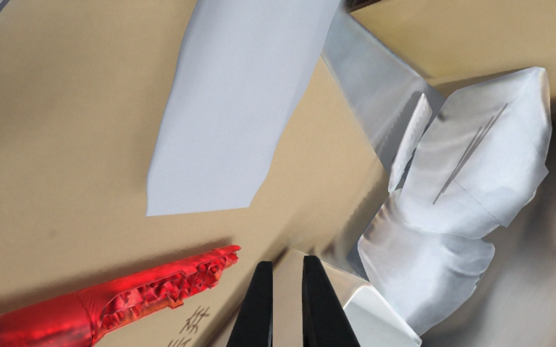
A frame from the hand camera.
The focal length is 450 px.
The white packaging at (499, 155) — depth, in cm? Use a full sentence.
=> The photo places the white packaging at (499, 155) at a depth of 43 cm.
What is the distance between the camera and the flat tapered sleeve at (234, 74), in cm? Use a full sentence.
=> Seen from the camera, the flat tapered sleeve at (234, 74) lies at a depth of 20 cm.
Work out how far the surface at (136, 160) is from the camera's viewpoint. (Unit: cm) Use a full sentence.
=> The distance from the camera to the surface at (136, 160) comes out to 23 cm.
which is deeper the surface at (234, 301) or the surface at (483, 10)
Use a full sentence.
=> Out of the surface at (234, 301) and the surface at (483, 10), the one further from the camera is the surface at (234, 301).
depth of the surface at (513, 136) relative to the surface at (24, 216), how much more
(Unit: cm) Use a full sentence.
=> The range offset of the surface at (513, 136) beyond the surface at (24, 216) is 22 cm.
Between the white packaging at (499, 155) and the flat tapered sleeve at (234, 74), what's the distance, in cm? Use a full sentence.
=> In the real scene, the white packaging at (499, 155) and the flat tapered sleeve at (234, 74) are separated by 33 cm, point to point.
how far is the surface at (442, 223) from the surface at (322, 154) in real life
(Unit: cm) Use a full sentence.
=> distance from the surface at (322, 154) to the surface at (442, 223) is roughly 17 cm
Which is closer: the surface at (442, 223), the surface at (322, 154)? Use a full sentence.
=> Between the surface at (442, 223) and the surface at (322, 154), the one more in the foreground is the surface at (322, 154).
